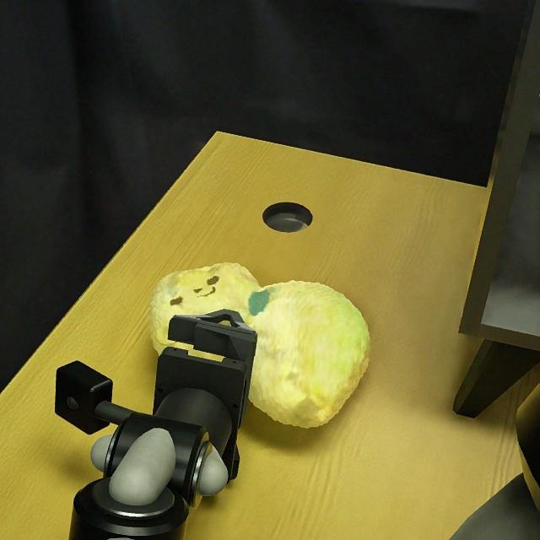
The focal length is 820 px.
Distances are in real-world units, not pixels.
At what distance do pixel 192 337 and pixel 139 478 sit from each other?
185mm

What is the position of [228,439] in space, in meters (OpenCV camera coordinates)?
(-0.031, 0.124, 0.598)

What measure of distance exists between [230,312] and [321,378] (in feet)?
0.30

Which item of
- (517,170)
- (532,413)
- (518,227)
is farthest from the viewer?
(518,227)

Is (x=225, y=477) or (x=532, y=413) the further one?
(x=225, y=477)

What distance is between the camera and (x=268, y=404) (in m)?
0.66

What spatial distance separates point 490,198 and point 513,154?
3.8 centimetres

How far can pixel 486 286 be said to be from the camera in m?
0.61

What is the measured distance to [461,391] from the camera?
730 mm

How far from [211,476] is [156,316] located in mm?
240

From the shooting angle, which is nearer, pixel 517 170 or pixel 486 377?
pixel 517 170

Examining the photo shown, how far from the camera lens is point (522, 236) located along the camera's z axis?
716 millimetres

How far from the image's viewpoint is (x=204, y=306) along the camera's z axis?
69.2 centimetres

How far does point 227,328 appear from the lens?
60.8 cm

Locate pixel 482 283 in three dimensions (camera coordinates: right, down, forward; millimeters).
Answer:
(158, 10, 607)

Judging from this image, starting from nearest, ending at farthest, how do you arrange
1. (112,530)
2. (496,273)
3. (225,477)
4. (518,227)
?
(112,530) → (225,477) → (496,273) → (518,227)

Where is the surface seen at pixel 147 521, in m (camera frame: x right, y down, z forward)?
(-0.065, 0.134, 0.435)

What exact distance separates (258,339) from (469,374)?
0.641 feet

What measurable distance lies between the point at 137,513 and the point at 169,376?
0.567ft

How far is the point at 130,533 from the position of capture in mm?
425

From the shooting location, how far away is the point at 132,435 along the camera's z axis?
48.9 centimetres

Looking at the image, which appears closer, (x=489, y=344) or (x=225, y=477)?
(x=225, y=477)

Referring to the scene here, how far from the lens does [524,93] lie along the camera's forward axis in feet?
1.66
